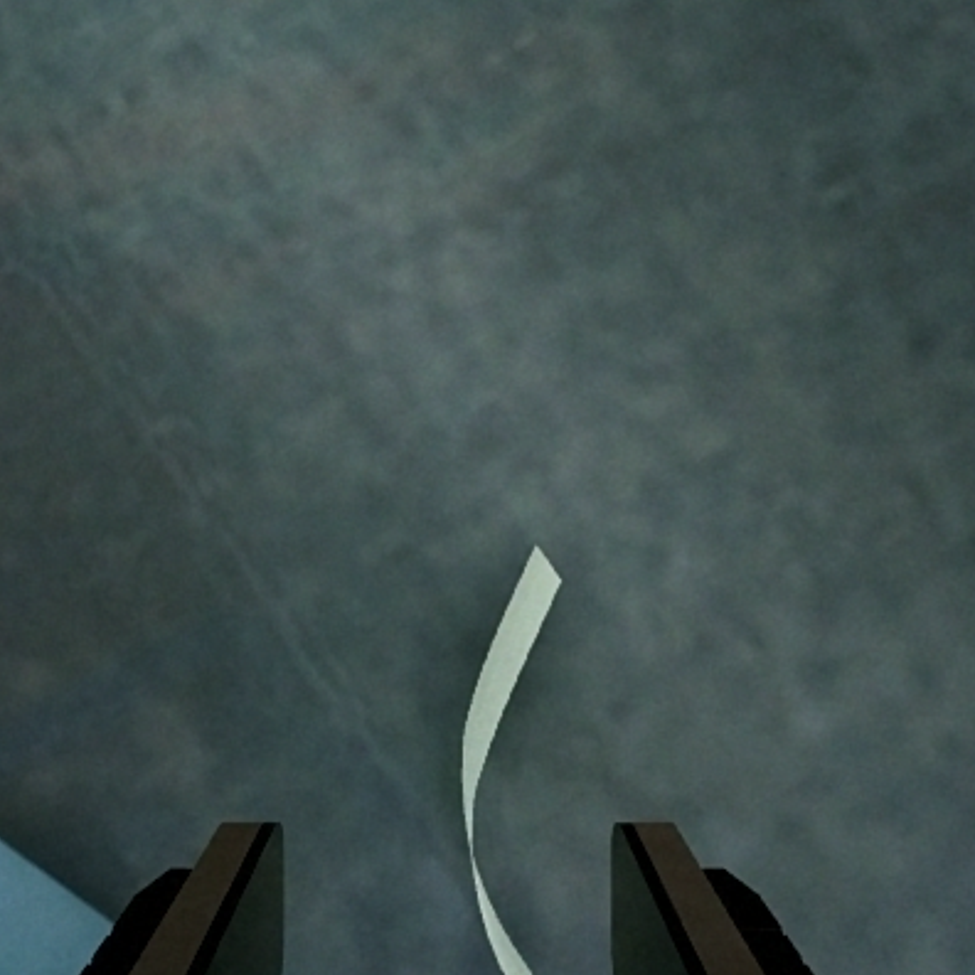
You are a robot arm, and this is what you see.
How much more must the gripper move forward for its fingers to be level with the pale green strip @ (x=498, y=678), in cm? Answer: 2.7
How much more must the gripper move forward for its fingers to be level with the surface at (x=16, y=954), in cm? Answer: 2.1
How much more must the gripper move forward for its fingers to be level with the surface at (x=540, y=574), in cm? Answer: 2.8
How much more must the gripper move forward for its fingers to be level with the surface at (x=75, y=917), in cm? Answer: 3.2
